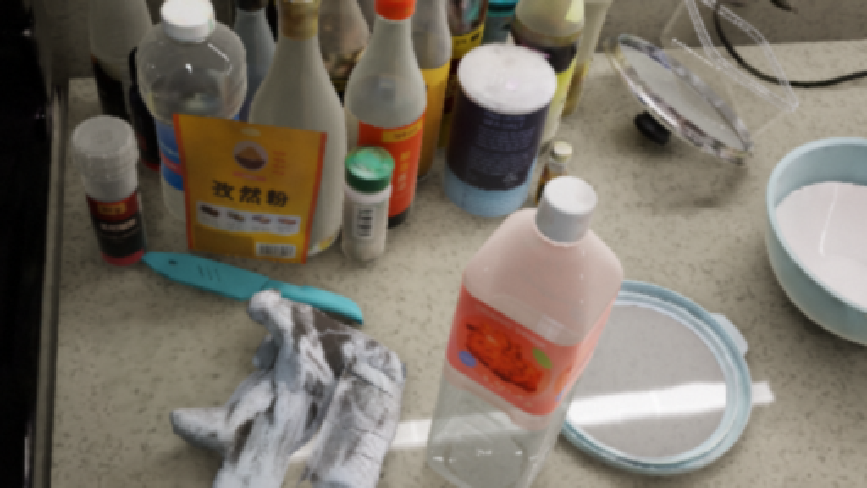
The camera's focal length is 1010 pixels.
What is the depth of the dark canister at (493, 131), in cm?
93.4
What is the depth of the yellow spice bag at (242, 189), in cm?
82.9
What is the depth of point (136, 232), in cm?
85.1
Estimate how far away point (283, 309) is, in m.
0.796
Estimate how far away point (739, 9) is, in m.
1.134
